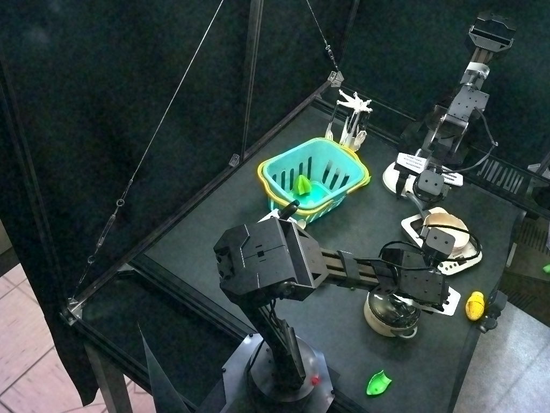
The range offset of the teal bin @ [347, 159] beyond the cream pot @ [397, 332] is 23.5 cm.
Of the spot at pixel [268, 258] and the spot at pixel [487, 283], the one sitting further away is the spot at pixel [487, 283].
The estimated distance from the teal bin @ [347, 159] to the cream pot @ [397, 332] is 45.9 cm.
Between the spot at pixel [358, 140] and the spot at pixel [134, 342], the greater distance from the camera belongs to the spot at pixel [358, 140].
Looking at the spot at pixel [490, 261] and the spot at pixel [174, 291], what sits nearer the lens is the spot at pixel [174, 291].
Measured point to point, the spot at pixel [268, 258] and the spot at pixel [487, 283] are 83.3 cm apart.
